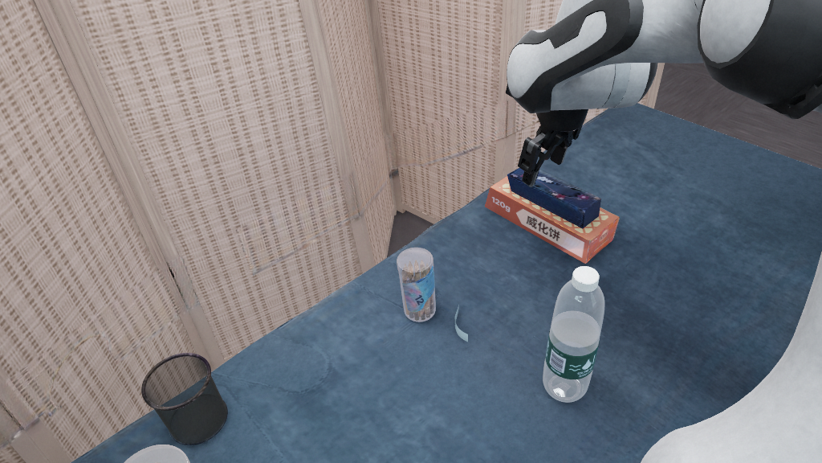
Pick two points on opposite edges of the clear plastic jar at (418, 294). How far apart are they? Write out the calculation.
Physical size ≈ 5.2 cm
Opposite edges: (402, 297), (434, 293)
Apparent size = √((434 - 402)² + (297 - 293)²) = 32 px
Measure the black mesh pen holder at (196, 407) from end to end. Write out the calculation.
Physical size ≈ 12.9 cm
Opposite edges: (161, 360), (216, 434)
Apparent size = √((216 - 161)² + (434 - 360)²) = 92 px
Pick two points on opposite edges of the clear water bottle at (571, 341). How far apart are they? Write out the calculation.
Physical size ≈ 6.3 cm
Opposite edges: (548, 337), (597, 347)
Apparent size = √((597 - 548)² + (347 - 337)²) = 50 px
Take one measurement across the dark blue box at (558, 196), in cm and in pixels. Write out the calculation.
Physical size ≈ 17.7 cm
Opposite edges: (510, 172), (598, 217)
Apparent size = √((598 - 510)² + (217 - 172)²) = 99 px
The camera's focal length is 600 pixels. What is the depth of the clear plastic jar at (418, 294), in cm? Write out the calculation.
Depth = focal length · physical size / apparent size = 600 · 5.2 / 32 = 97.5 cm
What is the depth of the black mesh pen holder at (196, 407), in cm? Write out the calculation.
Depth = focal length · physical size / apparent size = 600 · 12.9 / 92 = 84.1 cm
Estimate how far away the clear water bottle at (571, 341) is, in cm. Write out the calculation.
Depth = focal length · physical size / apparent size = 600 · 6.3 / 50 = 75.6 cm
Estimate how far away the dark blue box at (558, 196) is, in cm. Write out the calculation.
Depth = focal length · physical size / apparent size = 600 · 17.7 / 99 = 107.3 cm
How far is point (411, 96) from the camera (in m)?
1.967
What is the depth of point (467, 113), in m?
1.858
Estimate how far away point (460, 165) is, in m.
2.006
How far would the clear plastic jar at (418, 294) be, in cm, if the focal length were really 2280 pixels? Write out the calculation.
Depth = focal length · physical size / apparent size = 2280 · 5.2 / 32 = 370.5 cm
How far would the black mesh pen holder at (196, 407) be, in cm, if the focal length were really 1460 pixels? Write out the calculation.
Depth = focal length · physical size / apparent size = 1460 · 12.9 / 92 = 204.7 cm
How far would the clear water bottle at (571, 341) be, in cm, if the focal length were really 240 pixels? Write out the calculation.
Depth = focal length · physical size / apparent size = 240 · 6.3 / 50 = 30.2 cm
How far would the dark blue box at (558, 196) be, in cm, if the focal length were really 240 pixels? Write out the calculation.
Depth = focal length · physical size / apparent size = 240 · 17.7 / 99 = 42.9 cm
